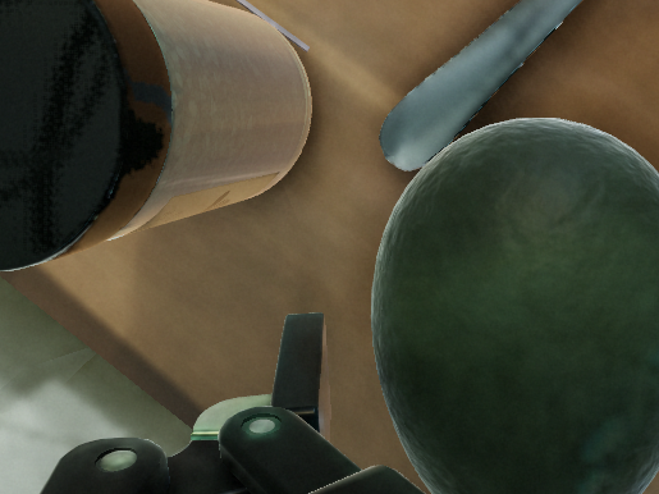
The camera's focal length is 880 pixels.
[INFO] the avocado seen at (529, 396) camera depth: 14 cm.
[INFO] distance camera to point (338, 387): 21 cm.
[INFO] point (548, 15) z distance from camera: 17 cm.
